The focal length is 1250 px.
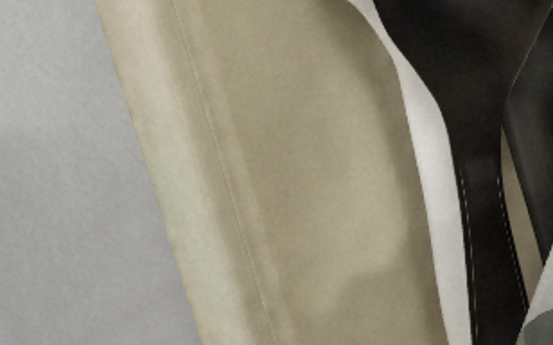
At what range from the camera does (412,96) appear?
0.580 ft

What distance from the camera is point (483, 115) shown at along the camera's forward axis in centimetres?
17.4

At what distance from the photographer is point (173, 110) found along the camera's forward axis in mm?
141

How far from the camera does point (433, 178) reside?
7.17 inches

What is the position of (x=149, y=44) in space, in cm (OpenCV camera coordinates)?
(-1.4, -1.4, 13.9)

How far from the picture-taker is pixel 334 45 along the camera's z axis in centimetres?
17.5

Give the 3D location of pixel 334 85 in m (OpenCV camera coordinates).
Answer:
(0.008, -0.012, 0.174)

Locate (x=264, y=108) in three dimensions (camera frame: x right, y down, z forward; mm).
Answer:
(-1, -8, 157)

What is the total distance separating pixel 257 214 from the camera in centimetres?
15.3

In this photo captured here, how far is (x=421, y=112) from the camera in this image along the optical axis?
178mm

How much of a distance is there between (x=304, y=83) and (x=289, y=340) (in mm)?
34

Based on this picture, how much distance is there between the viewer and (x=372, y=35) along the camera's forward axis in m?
0.185

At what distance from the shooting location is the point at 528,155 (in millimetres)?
180
